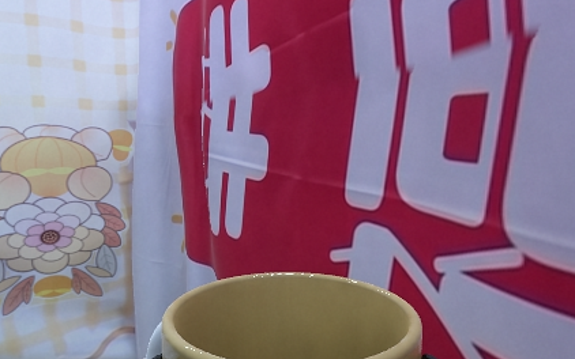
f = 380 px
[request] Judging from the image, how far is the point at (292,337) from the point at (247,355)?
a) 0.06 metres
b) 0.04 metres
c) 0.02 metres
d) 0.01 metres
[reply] c
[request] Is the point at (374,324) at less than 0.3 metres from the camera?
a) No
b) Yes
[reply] b
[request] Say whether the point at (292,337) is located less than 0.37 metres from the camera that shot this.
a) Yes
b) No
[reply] a
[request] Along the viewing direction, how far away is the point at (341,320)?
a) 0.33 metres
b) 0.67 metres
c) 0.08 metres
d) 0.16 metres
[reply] d
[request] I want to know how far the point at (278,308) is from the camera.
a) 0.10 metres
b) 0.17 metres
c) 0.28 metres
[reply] b
